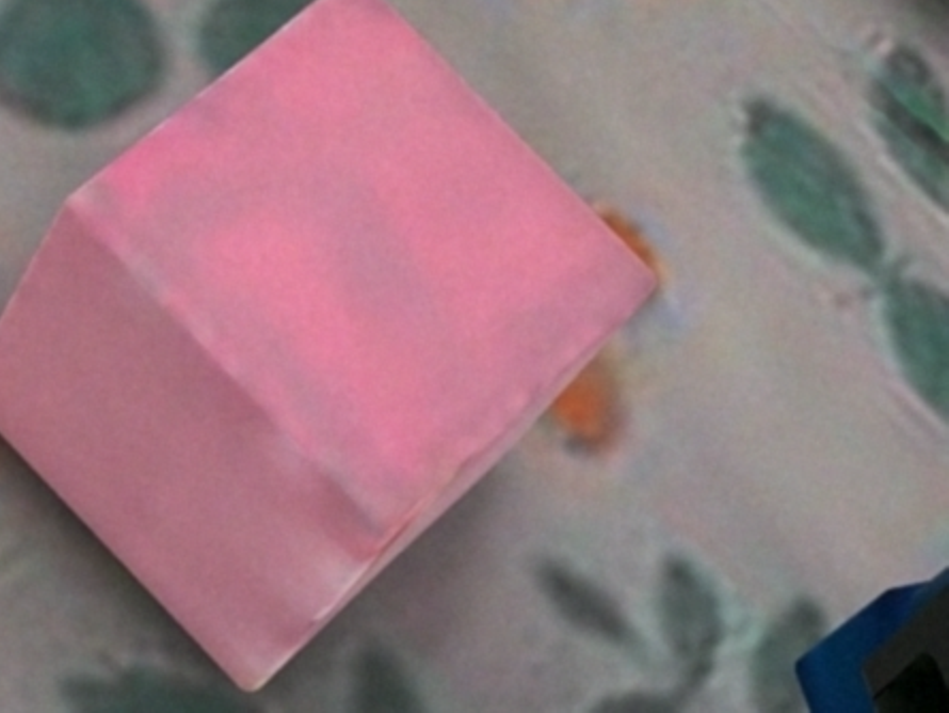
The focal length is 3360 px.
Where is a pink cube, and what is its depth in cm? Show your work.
Position in the image: (355, 195)
Endpoints: (82, 520), (502, 120)
Apparent size = sqrt((502 - 82)^2 + (520 - 120)^2) = 580 px
Actual size: about 9.5 cm
Distance = focal length * actual size / apparent size = 3360 * 9.5 / 580 = 55.0 cm
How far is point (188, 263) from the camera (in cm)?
50.5
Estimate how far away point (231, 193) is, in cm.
51.3
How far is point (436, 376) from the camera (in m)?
0.51
